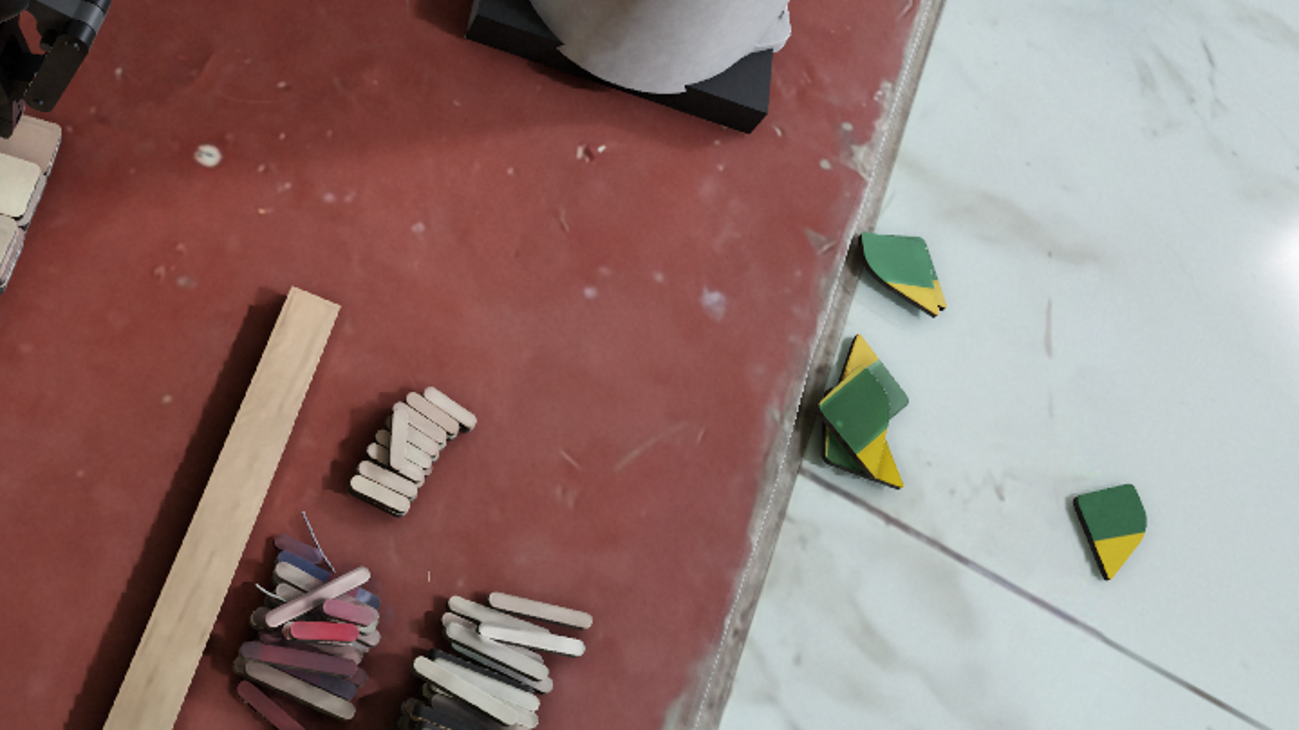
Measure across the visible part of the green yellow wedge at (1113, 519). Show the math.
Physical size ≈ 3.6 cm
Opposite edges: (1102, 490), (1129, 557)
Apparent size = √((1129 - 1102)² + (557 - 490)²) = 72 px
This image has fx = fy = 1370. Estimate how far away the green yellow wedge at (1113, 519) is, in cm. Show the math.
Depth = focal length × physical size / apparent size = 1370 × 3.6 / 72 = 68.5 cm
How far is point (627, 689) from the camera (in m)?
0.599
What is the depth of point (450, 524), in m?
0.612
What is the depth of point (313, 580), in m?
0.572
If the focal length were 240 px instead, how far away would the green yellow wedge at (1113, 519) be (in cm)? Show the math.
Depth = focal length × physical size / apparent size = 240 × 3.6 / 72 = 12.0 cm
